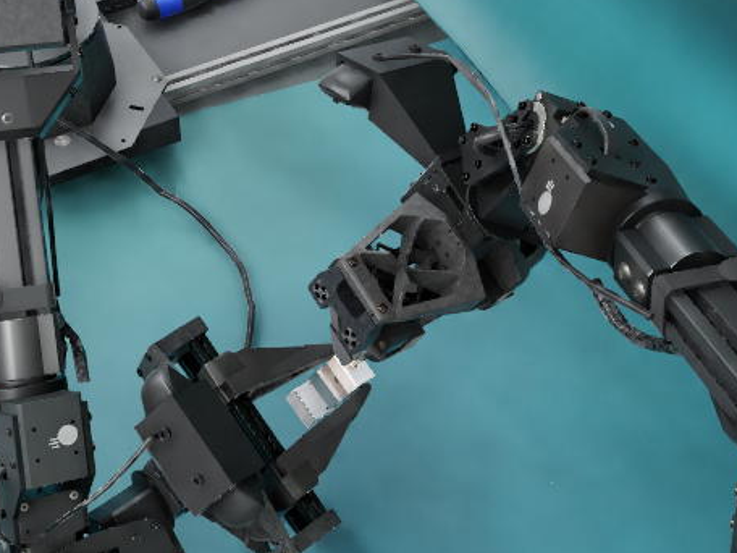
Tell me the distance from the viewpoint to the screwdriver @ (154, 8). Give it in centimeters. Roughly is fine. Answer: The screwdriver @ (154, 8) sits about 122 cm away.
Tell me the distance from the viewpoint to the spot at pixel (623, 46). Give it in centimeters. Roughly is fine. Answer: The spot at pixel (623, 46) sits about 104 cm away.
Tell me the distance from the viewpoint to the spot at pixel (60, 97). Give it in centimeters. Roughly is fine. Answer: The spot at pixel (60, 97) sits about 72 cm away.
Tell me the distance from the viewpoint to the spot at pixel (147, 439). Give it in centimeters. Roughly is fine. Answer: The spot at pixel (147, 439) sits about 68 cm away.
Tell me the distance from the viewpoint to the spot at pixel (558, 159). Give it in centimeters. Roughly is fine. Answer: The spot at pixel (558, 159) sits about 56 cm away.
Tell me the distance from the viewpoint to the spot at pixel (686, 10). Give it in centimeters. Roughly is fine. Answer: The spot at pixel (686, 10) sits about 96 cm away.
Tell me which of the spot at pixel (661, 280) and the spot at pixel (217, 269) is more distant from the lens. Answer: The more distant is the spot at pixel (217, 269).
